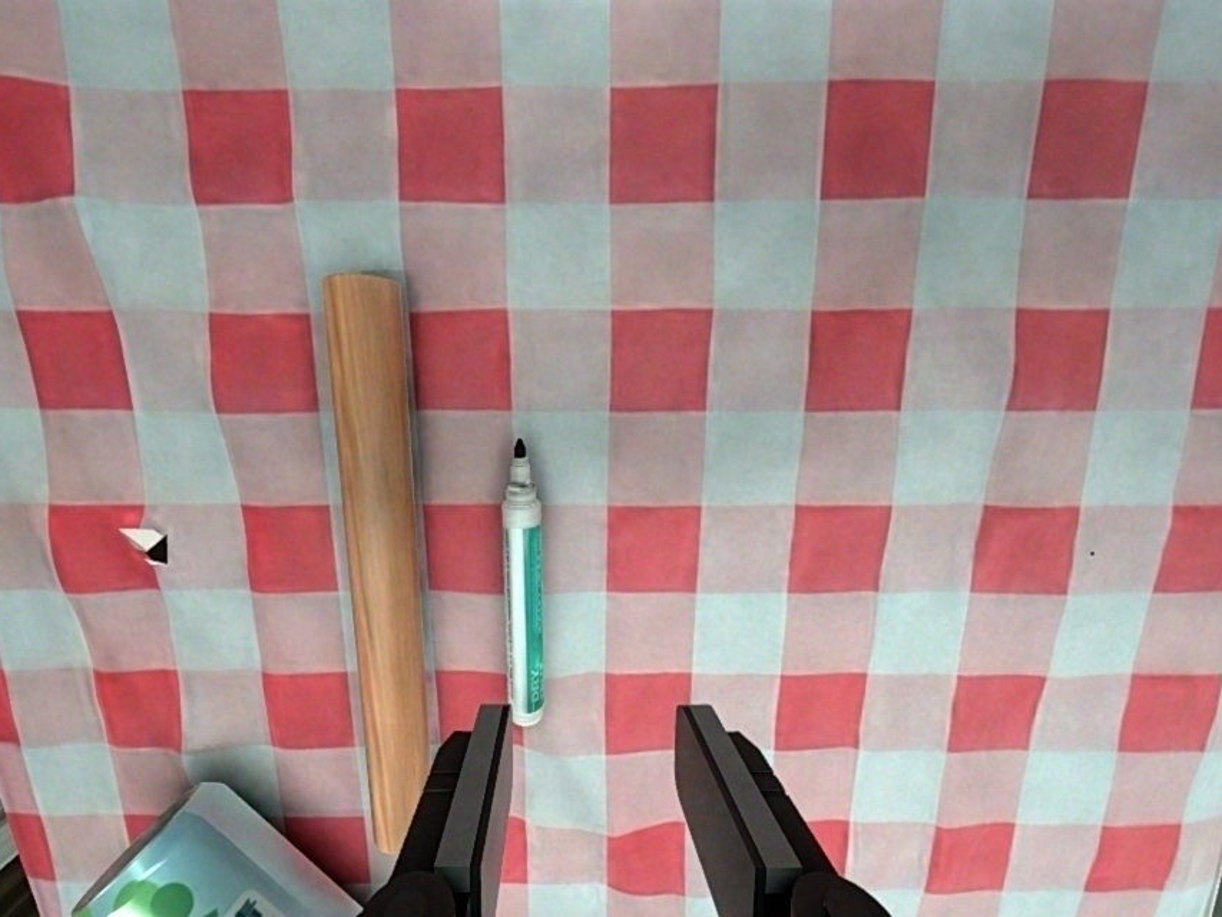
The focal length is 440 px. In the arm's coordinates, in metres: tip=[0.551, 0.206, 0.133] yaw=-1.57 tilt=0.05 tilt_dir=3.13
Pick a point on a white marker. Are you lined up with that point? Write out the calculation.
White marker: pixel (530, 611)
Spot straight below the gripper: (575, 565)
Error right in the image ≈ -0.019 m
Error up in the image ≈ -0.013 m
Image right, in the arm's axes = (cos(yaw), sin(yaw)) = (cos(-1.57), sin(-1.57)) = (0.001, -1.000)
Image up, in the arm's axes = (-sin(yaw), cos(yaw)) = (1.000, 0.001)
Move = error right × image right + error up × image up = -0.019 × (0.001, -1.000) + (-0.013) × (1.000, 0.001) = (-0.013, 0.019) m
Goal = tip + move = (0.551, 0.206) + (-0.013, 0.019) = (0.538, 0.225) m
Distance to move = √((-0.013)² + 0.019²) = 0.023 m
Lined up (within 0.02 m)? 0.023 ≥ 0.02, so no
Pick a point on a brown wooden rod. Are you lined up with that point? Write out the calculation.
Brown wooden rod: pixel (371, 443)
Spot straight below the gripper: (575, 565)
Error right in the image ≈ -0.077 m
Error up in the image ≈ 0.058 m
Image right, in the arm's axes = (cos(yaw), sin(yaw)) = (cos(-1.57), sin(-1.57)) = (0.001, -1.000)
Image up, in the arm's axes = (-sin(yaw), cos(yaw)) = (1.000, 0.001)
Move = error right × image right + error up × image up = -0.077 × (0.001, -1.000) + 0.058 × (1.000, 0.001) = (0.058, 0.077) m
Goal = tip + move = (0.551, 0.206) + (0.058, 0.077) = (0.609, 0.283) m
Distance to move = √(0.058² + 0.077²) = 0.096 m
Lined up (within 0.02 m)? 0.096 ≥ 0.02, so no
